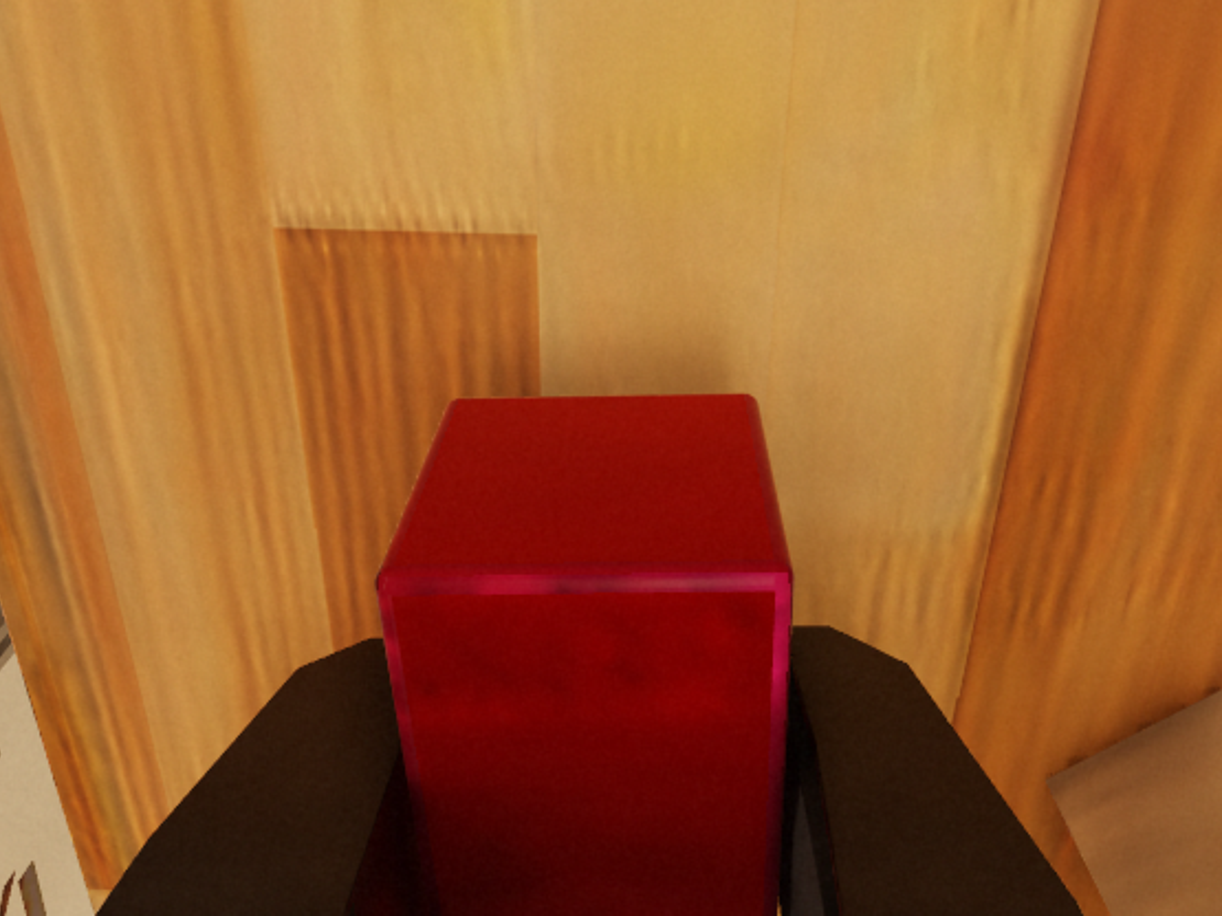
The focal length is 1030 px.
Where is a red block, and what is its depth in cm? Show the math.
Location: (551, 564)
Opposite edges: (385, 653), (790, 653)
Size in pixels = 790 - 385 = 405 px
Physical size ≈ 2.9 cm
Depth = focal length · physical size / size in pixels = 1030 · 2.9 / 405 = 7.4 cm
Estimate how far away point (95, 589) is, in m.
0.144
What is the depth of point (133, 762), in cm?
15.9
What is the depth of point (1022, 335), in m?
0.127
